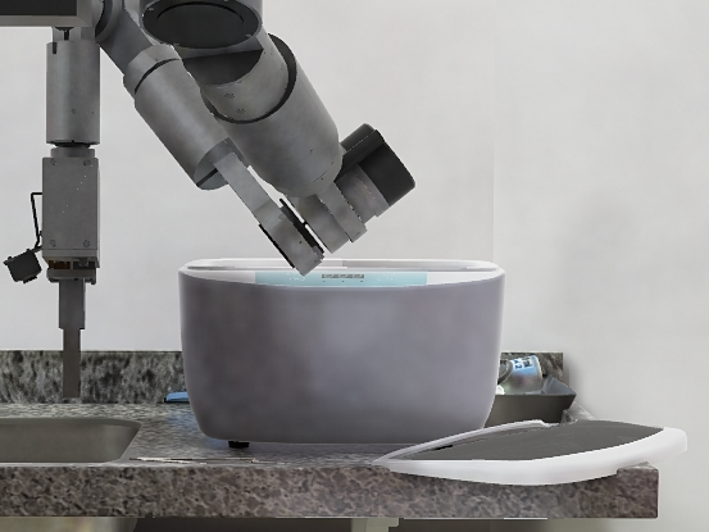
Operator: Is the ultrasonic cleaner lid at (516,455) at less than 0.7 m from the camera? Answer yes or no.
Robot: no
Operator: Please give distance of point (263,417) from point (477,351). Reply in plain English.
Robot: Measured in 3D, the distance from point (263,417) to point (477,351) is 0.19 m.
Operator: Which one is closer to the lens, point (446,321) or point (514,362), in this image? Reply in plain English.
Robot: Of point (446,321) and point (514,362), the camera is closer to point (446,321).
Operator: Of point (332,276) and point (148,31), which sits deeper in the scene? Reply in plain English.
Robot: Of the two, point (332,276) and point (148,31), the farther is point (332,276).
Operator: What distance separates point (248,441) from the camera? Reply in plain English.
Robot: Relative to the camera, point (248,441) sits at a depth of 1.56 m.
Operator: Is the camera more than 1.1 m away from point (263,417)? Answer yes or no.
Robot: yes
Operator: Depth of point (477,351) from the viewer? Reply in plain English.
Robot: Along the camera's viewing axis, point (477,351) is 1.53 m out.
